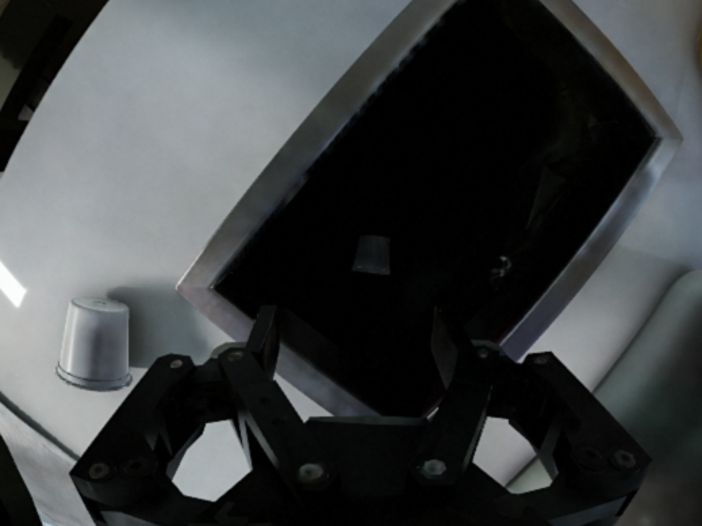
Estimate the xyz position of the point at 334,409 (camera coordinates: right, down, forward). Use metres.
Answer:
(-0.009, 0.089, 0.243)

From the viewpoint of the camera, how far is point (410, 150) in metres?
0.51

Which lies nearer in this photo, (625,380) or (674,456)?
(674,456)

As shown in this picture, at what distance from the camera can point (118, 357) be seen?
0.680 ft

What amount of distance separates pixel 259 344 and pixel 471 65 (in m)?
0.48

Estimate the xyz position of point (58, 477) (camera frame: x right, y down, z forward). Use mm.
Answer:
(-245, 186, 261)

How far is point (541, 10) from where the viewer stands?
0.20m

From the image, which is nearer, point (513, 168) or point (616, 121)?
point (616, 121)

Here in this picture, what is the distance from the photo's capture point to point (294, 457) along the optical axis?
0.08 meters

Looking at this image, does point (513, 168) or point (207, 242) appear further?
point (513, 168)

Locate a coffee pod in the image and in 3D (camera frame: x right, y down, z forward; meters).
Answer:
(88,321), at (-0.141, 0.033, 0.194)

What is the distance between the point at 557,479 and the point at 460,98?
19.32 inches

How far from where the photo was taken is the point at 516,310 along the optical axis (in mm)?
246

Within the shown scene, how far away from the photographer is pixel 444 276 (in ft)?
1.45

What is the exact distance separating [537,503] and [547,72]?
46.2cm

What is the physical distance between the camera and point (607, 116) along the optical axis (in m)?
0.24

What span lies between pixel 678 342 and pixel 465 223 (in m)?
0.30

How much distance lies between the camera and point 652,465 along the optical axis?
165mm
